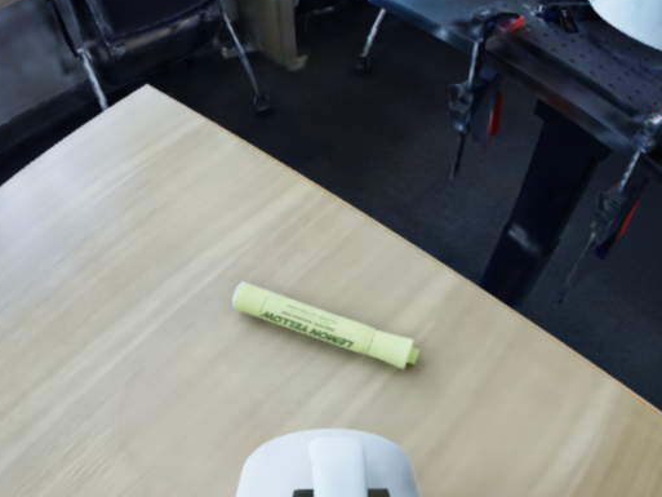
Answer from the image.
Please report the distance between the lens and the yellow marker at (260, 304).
28.9 cm
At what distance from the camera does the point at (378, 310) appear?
30.6 cm
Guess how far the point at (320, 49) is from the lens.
184.3 cm
